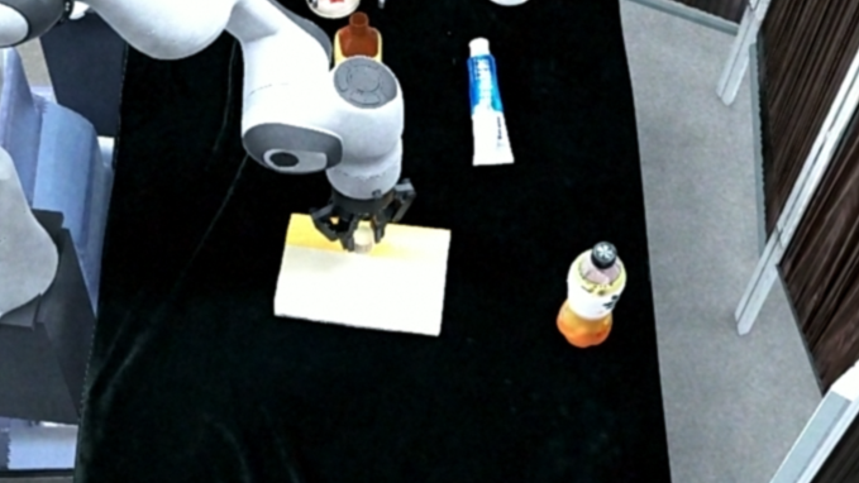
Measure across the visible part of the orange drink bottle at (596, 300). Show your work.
Real span ≈ 6.0 cm
Edges: (568, 293), (614, 305)
Span in the image = √((614 - 568)² + (305 - 293)²) = 48 px
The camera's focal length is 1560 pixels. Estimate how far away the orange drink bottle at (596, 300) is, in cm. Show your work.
Depth = focal length · real span / span in the image = 1560 · 6.0 / 48 = 195.0 cm
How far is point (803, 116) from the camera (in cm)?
250.2
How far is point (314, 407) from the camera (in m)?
1.94
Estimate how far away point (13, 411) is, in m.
2.24
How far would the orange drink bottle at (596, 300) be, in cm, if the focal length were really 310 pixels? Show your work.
Depth = focal length · real span / span in the image = 310 · 6.0 / 48 = 38.8 cm
